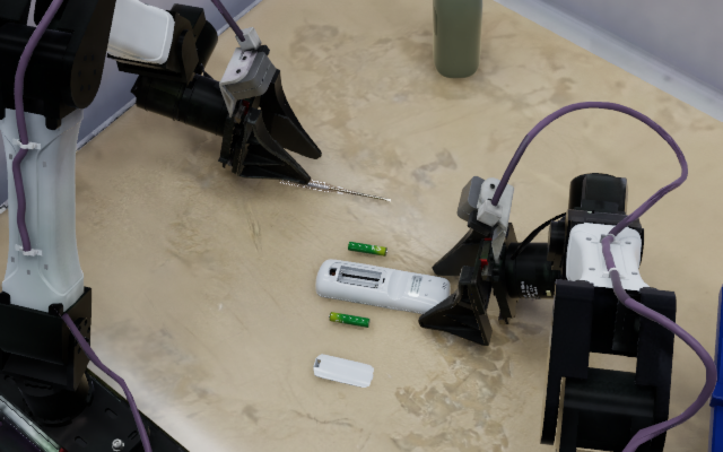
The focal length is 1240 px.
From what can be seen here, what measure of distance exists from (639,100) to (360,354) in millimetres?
481

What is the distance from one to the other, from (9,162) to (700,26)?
81.3 centimetres

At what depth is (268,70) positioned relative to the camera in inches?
50.52

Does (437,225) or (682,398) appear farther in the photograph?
(437,225)

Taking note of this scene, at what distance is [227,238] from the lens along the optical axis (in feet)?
4.596

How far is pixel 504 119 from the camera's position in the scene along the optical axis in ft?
4.877

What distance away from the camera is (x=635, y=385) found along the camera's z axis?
928mm

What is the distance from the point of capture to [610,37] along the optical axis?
5.146ft

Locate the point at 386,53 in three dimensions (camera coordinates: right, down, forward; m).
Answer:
(0.032, -0.216, 1.559)

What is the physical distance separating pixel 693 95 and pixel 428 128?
328 mm

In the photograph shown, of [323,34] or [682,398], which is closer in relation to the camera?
[682,398]

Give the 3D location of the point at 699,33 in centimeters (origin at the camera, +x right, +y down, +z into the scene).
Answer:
(39.8, -22.7, 146.1)

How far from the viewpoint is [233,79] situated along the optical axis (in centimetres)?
127.2

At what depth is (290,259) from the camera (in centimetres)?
138.0

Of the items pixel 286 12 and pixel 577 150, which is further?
pixel 286 12

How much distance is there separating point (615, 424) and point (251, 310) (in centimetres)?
52.5

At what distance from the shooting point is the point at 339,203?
1423mm
